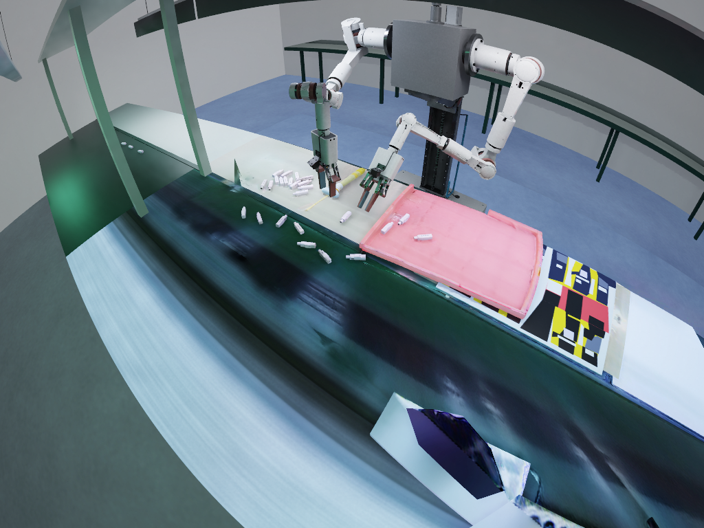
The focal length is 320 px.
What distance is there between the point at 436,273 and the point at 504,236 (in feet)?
0.999

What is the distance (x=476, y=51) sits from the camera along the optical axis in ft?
2.890

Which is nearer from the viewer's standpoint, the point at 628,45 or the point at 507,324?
the point at 628,45

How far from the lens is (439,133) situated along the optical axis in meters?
1.408

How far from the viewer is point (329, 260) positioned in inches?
35.84

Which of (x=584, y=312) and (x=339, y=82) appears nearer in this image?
(x=584, y=312)

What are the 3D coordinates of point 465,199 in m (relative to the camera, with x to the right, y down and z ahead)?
(0.624, -0.352, 1.678)

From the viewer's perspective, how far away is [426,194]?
112.0 cm

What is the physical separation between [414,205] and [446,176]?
1.910 feet

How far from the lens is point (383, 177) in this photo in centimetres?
98.0

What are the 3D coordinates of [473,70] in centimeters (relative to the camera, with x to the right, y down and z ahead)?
(42.5, -67.8, 94.0)

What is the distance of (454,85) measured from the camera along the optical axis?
3.224 feet

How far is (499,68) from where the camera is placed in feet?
2.857

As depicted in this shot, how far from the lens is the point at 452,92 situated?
1005 millimetres

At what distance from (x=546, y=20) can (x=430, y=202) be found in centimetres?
70.5

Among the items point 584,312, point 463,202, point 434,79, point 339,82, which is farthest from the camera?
point 463,202

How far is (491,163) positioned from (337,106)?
1.925 feet

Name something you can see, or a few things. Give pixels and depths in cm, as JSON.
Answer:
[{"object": "pink tray", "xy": [467, 254], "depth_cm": 90.9}]
